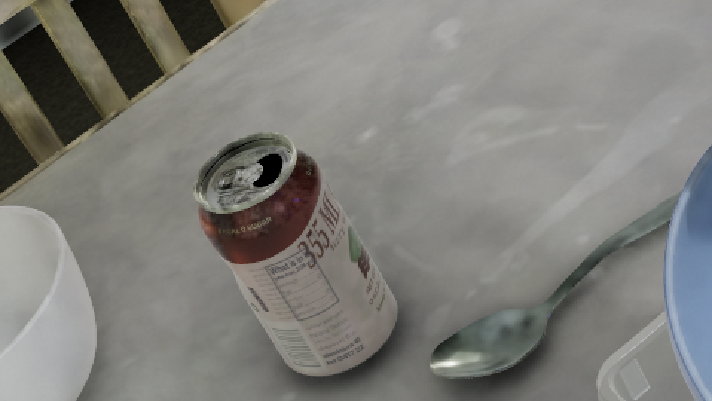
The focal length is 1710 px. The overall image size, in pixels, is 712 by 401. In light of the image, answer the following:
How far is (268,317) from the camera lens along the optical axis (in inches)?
33.18

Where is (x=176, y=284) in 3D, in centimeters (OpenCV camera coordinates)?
(-10.4, 4.8, 98.6)

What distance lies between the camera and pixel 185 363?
929 millimetres

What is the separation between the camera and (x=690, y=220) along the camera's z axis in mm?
582

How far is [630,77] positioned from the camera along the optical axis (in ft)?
3.129

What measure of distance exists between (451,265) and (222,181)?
0.472 ft

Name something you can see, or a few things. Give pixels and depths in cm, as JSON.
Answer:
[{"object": "silver spoon", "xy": [485, 343], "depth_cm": 83.6}]

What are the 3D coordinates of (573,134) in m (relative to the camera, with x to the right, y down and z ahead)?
(0.119, -0.036, 0.938)

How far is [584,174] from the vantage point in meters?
0.908

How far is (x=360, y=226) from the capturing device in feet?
3.133

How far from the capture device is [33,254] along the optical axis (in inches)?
38.56

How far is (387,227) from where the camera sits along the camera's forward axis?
94.4cm
